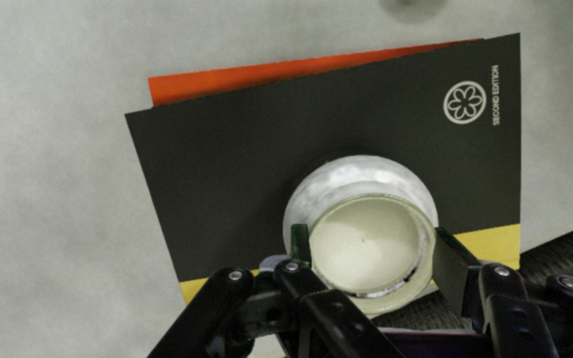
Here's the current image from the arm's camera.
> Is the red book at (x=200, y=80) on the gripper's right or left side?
Hmm, left.
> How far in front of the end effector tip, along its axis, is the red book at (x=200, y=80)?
Approx. 0.110 m.
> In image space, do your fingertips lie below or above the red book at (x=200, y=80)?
In the image, the fingertips are below the red book at (x=200, y=80).
